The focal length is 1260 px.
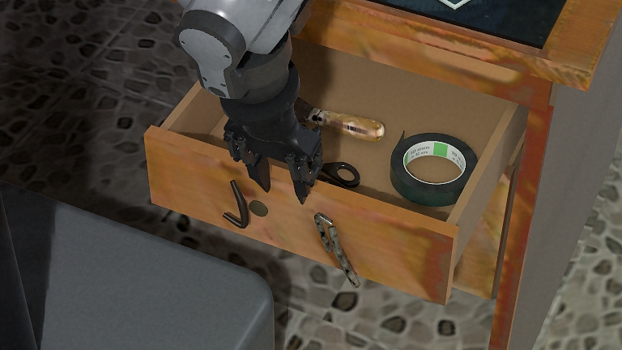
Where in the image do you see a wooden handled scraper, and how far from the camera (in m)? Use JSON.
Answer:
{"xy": [349, 127], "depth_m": 1.449}

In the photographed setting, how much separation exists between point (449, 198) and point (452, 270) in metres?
0.117

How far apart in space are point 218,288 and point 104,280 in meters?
0.158

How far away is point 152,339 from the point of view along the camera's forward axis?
166.1cm

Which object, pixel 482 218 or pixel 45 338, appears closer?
pixel 482 218

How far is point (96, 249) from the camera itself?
69.80 inches

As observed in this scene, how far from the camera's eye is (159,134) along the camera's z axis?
4.393 feet

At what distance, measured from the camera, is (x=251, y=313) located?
1.694m

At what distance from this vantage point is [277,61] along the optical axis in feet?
3.508

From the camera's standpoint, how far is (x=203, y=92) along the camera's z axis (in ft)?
4.631

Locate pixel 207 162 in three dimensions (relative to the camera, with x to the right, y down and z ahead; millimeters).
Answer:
(-108, -13, 1323)

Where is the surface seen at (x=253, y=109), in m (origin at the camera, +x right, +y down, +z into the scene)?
(-0.050, -0.057, 1.114)

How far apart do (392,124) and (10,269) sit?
0.477m

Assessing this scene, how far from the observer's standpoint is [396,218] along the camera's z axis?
1.254m

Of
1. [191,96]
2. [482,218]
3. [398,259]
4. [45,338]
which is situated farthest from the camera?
[45,338]

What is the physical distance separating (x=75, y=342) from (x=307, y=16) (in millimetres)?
710

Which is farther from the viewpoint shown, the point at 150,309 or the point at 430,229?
the point at 150,309

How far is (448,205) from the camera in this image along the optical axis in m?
1.383
